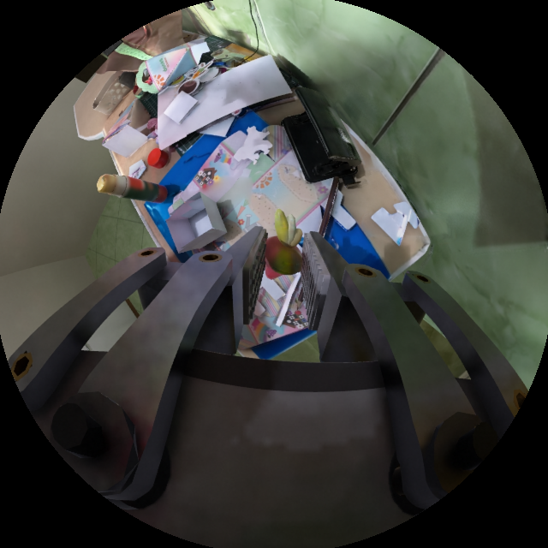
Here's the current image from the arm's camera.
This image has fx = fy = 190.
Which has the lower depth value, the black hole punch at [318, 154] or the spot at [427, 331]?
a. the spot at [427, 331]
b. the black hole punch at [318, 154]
b
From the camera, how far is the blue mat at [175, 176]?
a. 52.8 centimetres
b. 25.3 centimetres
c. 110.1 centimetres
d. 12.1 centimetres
b
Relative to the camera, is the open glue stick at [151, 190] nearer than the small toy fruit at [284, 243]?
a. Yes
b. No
b
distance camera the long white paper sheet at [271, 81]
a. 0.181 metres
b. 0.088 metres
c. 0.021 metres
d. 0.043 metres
a
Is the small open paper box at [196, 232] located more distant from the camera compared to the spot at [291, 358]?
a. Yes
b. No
b
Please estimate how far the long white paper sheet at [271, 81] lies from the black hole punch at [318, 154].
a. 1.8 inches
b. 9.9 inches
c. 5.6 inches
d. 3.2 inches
c
